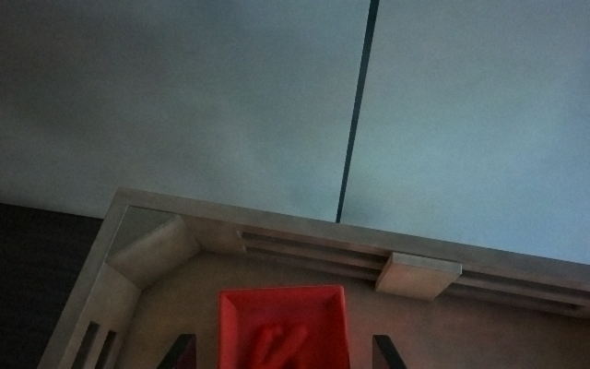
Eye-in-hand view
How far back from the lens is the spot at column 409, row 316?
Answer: 0.218 m.
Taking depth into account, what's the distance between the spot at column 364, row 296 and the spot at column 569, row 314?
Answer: 0.107 m.
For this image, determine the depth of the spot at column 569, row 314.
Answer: 0.215 m.
